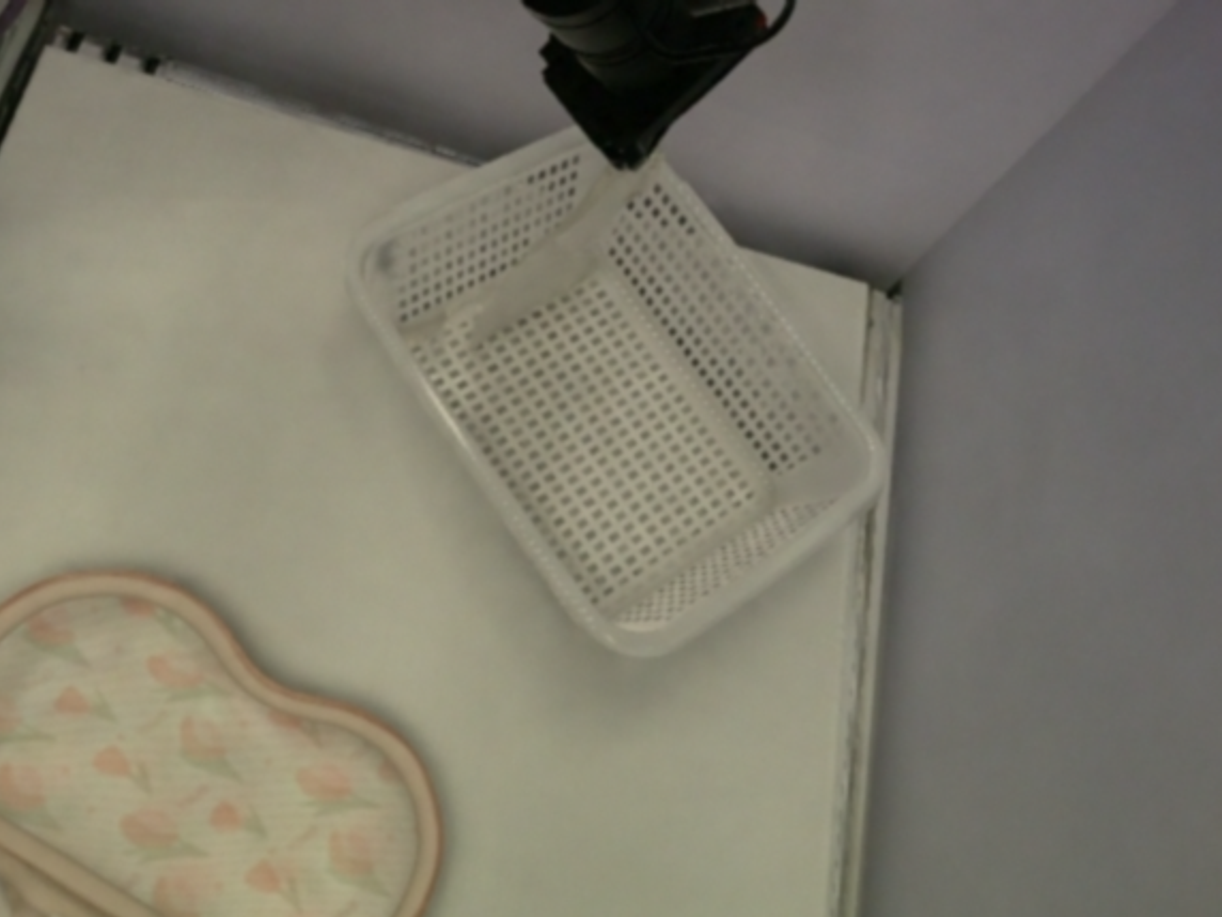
- estimated width of the white plastic basket (millimetres): 356
